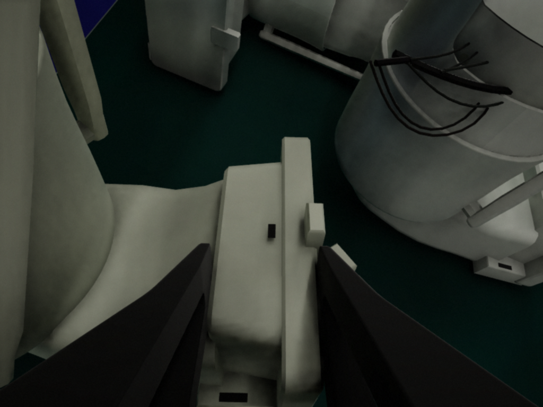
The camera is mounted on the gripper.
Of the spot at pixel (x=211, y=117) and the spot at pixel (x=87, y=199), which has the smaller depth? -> The spot at pixel (x=87, y=199)
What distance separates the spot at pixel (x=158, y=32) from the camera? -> Approximately 26.3 cm
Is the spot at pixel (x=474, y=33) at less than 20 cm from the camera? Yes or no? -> Yes
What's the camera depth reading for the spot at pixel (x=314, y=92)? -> Approximately 31.8 cm
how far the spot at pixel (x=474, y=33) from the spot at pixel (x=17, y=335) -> Approximately 16.2 cm
